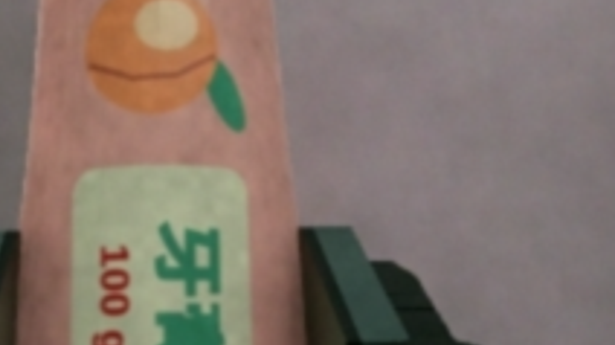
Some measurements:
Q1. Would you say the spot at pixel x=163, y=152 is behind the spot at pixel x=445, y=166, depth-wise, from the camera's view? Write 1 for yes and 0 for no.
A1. 0

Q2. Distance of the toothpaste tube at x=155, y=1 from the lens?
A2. about 15.1 cm

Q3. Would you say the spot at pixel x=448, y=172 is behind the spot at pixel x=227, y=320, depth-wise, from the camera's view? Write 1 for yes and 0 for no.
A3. 1

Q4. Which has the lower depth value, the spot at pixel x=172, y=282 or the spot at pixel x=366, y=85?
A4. the spot at pixel x=172, y=282

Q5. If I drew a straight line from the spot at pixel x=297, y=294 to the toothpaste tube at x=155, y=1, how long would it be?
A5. about 4.3 cm

